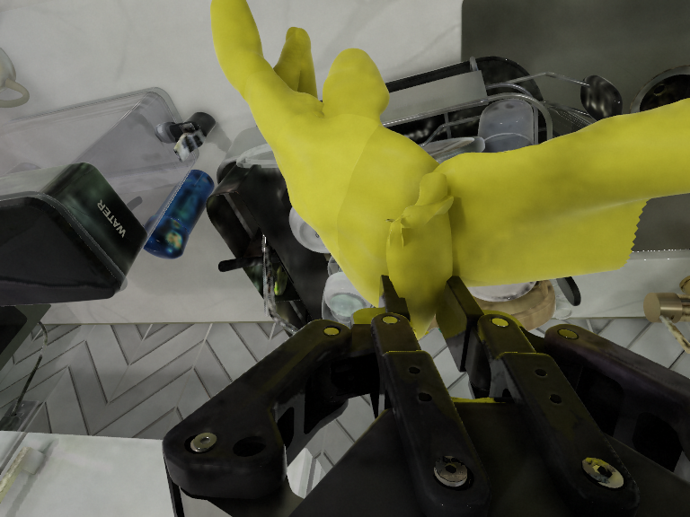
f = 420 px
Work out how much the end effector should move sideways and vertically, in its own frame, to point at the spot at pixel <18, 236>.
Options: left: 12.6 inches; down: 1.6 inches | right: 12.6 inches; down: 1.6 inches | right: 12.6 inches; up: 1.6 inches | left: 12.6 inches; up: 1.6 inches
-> left: 12.6 inches; down: 1.6 inches
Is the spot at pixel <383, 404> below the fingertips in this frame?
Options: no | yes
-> yes
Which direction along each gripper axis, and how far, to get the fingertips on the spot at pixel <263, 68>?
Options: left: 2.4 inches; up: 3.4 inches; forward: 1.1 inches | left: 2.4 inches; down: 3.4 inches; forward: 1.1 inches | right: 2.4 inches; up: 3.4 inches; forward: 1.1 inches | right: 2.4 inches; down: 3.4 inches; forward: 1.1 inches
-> left: 2.4 inches; up: 3.4 inches; forward: 1.1 inches
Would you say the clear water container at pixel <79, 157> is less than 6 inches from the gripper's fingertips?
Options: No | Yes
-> No
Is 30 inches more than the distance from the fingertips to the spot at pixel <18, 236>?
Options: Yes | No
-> Yes
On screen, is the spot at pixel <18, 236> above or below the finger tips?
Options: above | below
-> above
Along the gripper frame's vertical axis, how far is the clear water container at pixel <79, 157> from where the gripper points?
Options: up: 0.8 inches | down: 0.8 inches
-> up: 0.8 inches
